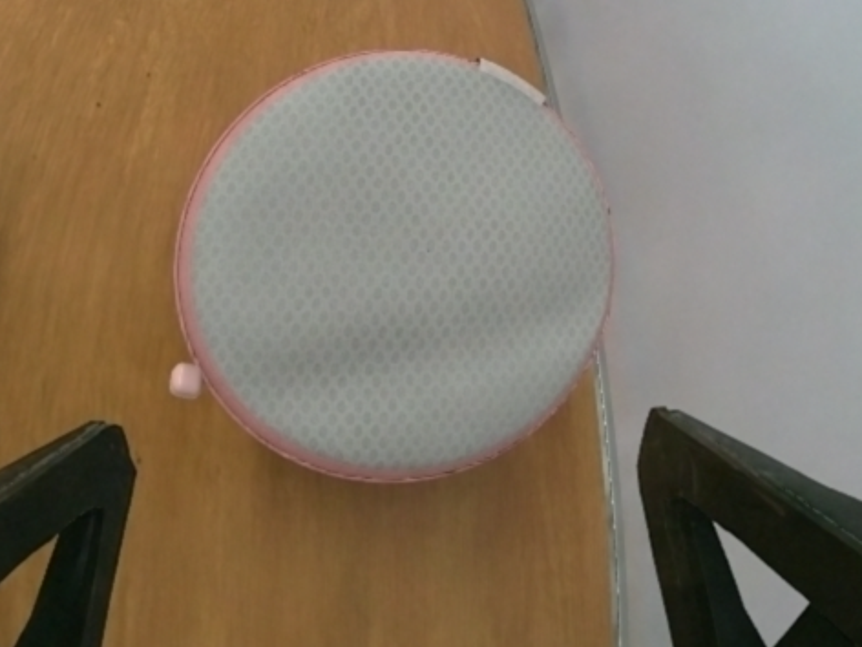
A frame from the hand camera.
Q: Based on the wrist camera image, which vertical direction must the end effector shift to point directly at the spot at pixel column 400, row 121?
Up
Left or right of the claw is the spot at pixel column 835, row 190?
Right
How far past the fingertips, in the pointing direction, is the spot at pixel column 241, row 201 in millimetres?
99 millimetres
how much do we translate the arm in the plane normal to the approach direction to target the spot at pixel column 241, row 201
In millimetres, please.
Left: 45 millimetres, up: 9 millimetres
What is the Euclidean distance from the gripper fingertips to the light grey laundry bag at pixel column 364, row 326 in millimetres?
93 millimetres
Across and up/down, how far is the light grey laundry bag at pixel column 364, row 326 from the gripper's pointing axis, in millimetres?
Left: 7 millimetres, down: 29 millimetres
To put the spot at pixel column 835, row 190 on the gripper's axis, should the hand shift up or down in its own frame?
Down
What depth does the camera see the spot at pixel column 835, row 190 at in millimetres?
298 millimetres
